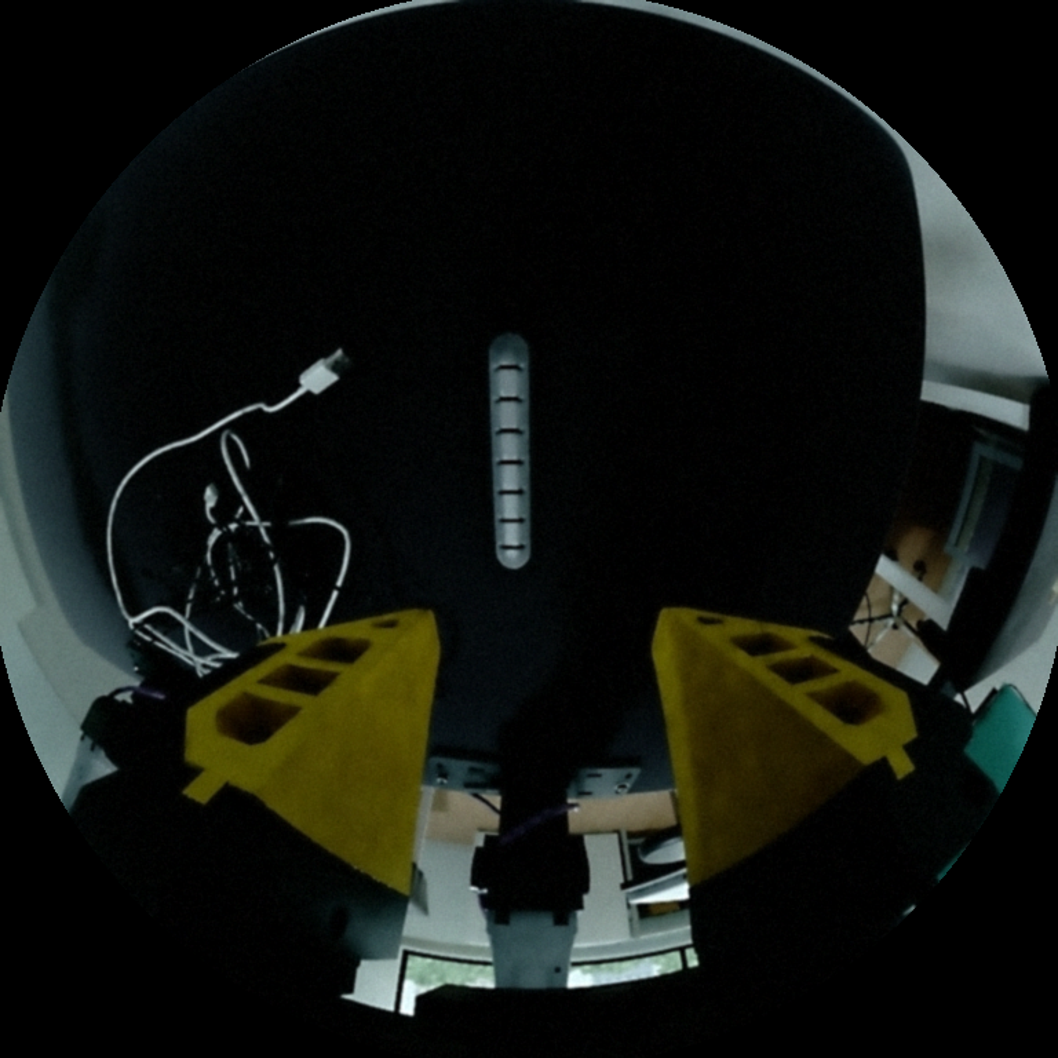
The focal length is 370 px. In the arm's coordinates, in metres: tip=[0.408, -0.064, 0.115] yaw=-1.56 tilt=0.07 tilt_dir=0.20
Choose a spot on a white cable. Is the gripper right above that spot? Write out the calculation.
White cable: at (334, 365)
Where the gripper would land: (540, 483)
Gap right in the picture ≈ -0.105 m
Gap up in the picture ≈ 0.069 m
Picture right, in the arm's axes = (cos(yaw), sin(yaw)) = (cos(-1.56), sin(-1.56)) = (0.011, -1.000)
Picture up, in the arm's axes = (-sin(yaw), cos(yaw)) = (1.000, 0.011)
Move = gap right × picture right + gap up × picture up = -0.105 × (0.011, -1.000) + 0.069 × (1.000, 0.011) = (0.068, 0.106) m
Target = tip + move = (0.408, -0.064) + (0.068, 0.106) = (0.476, 0.042) m
Length of the move = √(0.068² + 0.106²) = 0.126 m
Lined up (within 0.02 m)? 0.126 ≥ 0.02, so no
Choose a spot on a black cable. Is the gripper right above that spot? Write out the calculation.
Black cable: at (199, 602)
Where the gripper would land: (540, 483)
Gap right in the picture ≈ -0.239 m
Gap up in the picture ≈ -0.066 m
Picture right, in the arm's axes = (cos(yaw), sin(yaw)) = (cos(-1.56), sin(-1.56)) = (0.011, -1.000)
Picture up, in the arm's axes = (-sin(yaw), cos(yaw)) = (1.000, 0.011)
Move = gap right × picture right + gap up × picture up = -0.239 × (0.011, -1.000) + (-0.066) × (1.000, 0.011) = (-0.069, 0.238) m
Target = tip + move = (0.408, -0.064) + (-0.069, 0.238) = (0.339, 0.174) m
Length of the move = √((-0.069)² + 0.238²) = 0.248 m
Lined up (within 0.02 m)? 0.248 ≥ 0.02, so no
